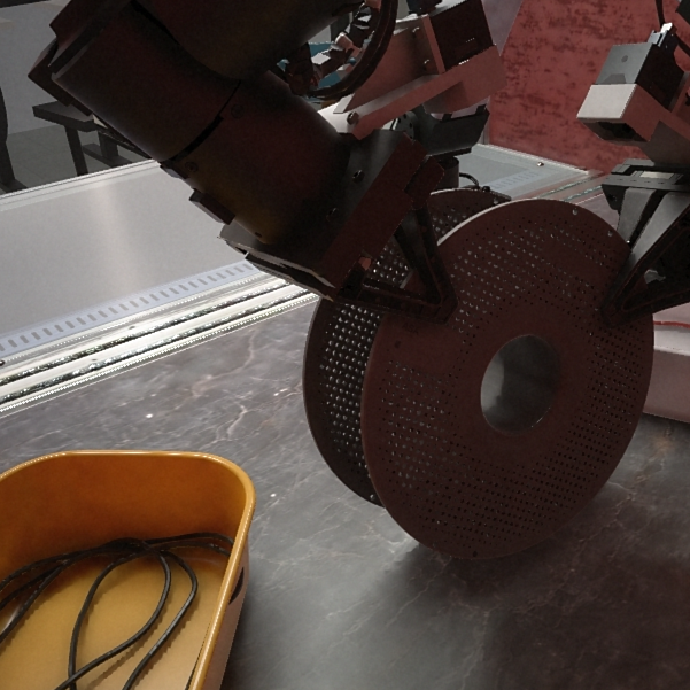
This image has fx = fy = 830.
> I'd like the distance from the camera to the spot at pixel 454,682. Give it in centimetres. Number only.
42.2
> Relative to the camera, is the spot at pixel 660,490 farther off than the spot at pixel 416,463?
yep
> Compare the depth of the spot at pixel 409,53 and the spot at pixel 555,252. Which is farther?
spot at pixel 555,252
> Guess how far the spot at pixel 431,511 is from the lens. Give it in centimetres. Number only.
43.2
